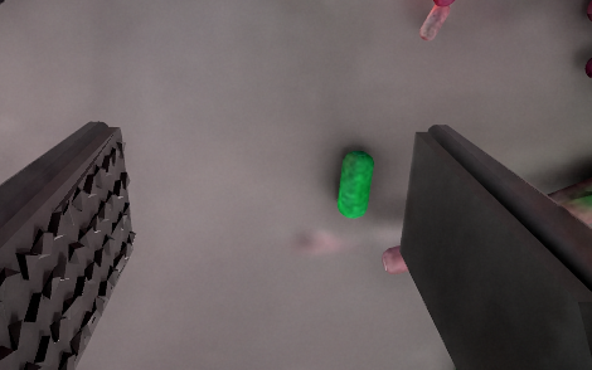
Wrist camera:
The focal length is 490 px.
Relative to the camera, the small green pellet at (350, 185) sits at a depth of 0.15 m.
In camera coordinates, the spot at (286, 113) has a depth of 0.15 m.
Measured in 3D, the distance from the small green pellet at (350, 185) to the spot at (286, 113) is 0.03 m.
The spot at (486, 191) lies at roughly 0.06 m from the camera.
Comparing how far the spot at (120, 205) and the spot at (520, 92) are from the camera, the farther is the spot at (520, 92).
